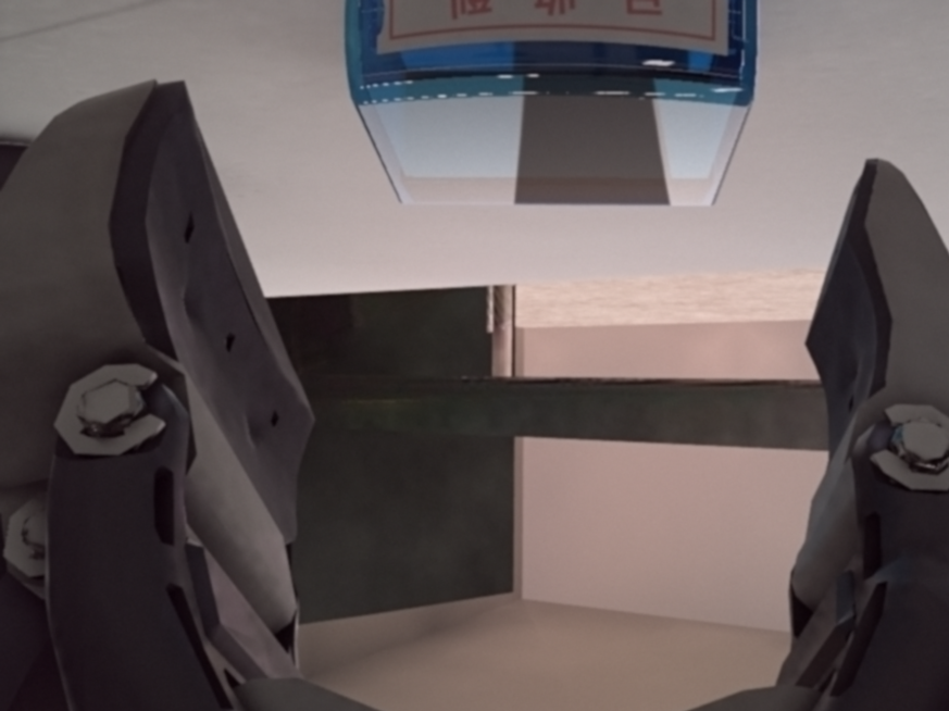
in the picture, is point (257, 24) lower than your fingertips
No.
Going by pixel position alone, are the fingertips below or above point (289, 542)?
Above.
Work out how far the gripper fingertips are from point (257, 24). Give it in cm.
About 4.6 cm.
